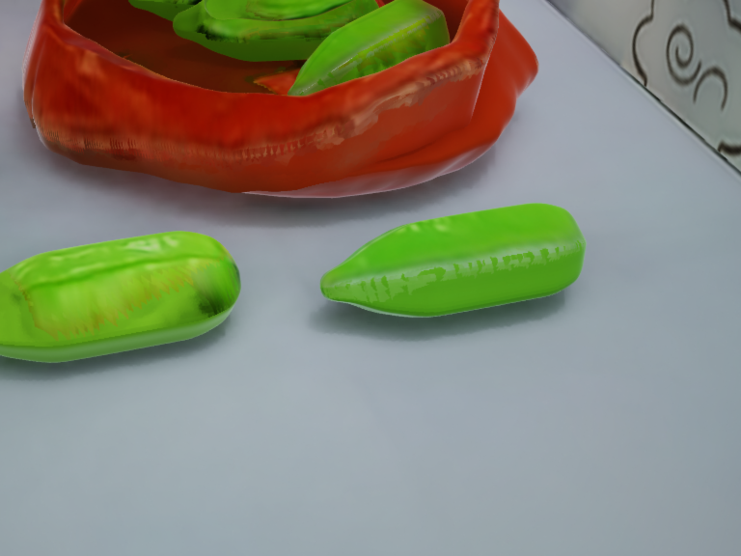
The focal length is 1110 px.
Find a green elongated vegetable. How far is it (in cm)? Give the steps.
Pixel: (400, 257)
Endpoints: (319, 286), (586, 242)
Size in the image = √((586 − 319)² + (286 − 242)²) = 271 px
Actual size ≈ 12.3 cm
Distance = focal length × actual size ÷ size in the image = 1110 × 12.3 ÷ 271 = 50.4 cm
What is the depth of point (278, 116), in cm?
51.4
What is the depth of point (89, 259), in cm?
45.8
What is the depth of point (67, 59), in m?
0.545
